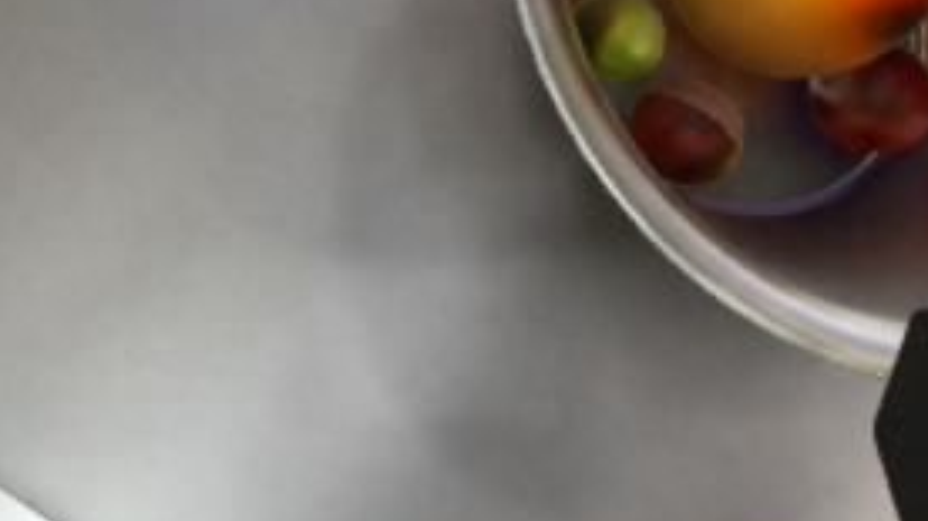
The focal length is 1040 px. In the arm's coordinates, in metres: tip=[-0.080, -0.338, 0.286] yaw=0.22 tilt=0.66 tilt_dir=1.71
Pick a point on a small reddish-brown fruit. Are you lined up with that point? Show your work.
Small reddish-brown fruit: pixel (674, 122)
Where the gripper would land if lowered vertically: (333, 320)
Offset right in the image ≈ 0.084 m
Offset up in the image ≈ 0.050 m
Image right, in the arm's axes = (cos(yaw), sin(yaw)) = (cos(0.22), sin(0.22)) = (0.976, 0.218)
Image up, in the arm's axes = (-sin(yaw), cos(yaw)) = (-0.218, 0.976)
Move = offset right * image right + offset up * image up = 0.084 * (0.976, 0.218) + 0.050 * (-0.218, 0.976) = (0.071, 0.067) m
New position = tip + move = (-0.080, -0.338) + (0.071, 0.067) = (-0.009, -0.271) m
Length of the move = sqrt(0.071^2 + 0.067^2) = 0.098 m
Lined up (within 0.02 m)? 0.098 >= 0.02, so no
